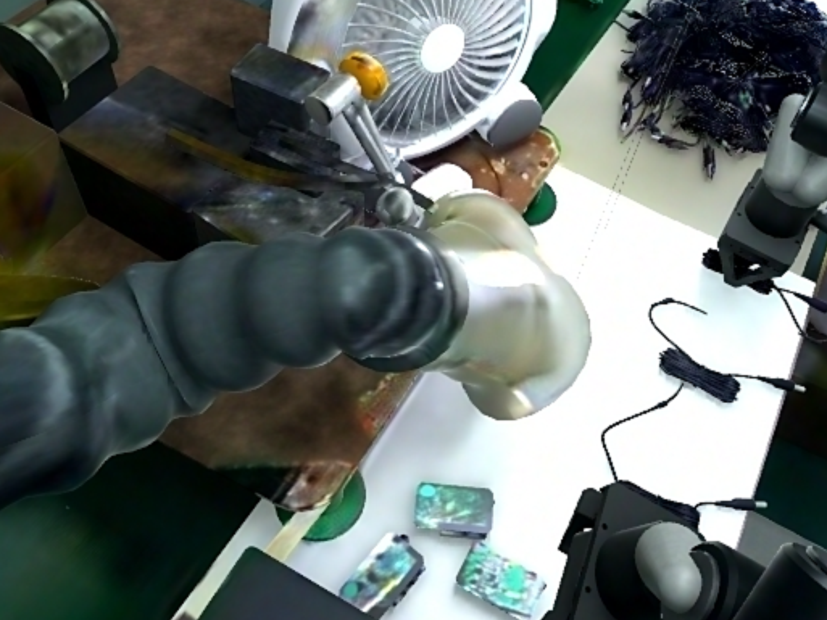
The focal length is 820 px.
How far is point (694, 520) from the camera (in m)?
0.708
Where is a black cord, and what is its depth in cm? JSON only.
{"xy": [811, 301], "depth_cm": 82.4}
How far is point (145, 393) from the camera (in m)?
0.459
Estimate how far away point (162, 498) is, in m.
0.692
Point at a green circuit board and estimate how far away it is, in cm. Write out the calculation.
Location: (508, 577)
Opposite edges: (464, 561), (537, 602)
Size in pixels = sqrt((537 - 464)^2 + (602 - 561)^2) = 84 px
True size: about 6.5 cm
Depth = focal length * true size / size in pixels = 820 * 6.5 / 84 = 63.5 cm
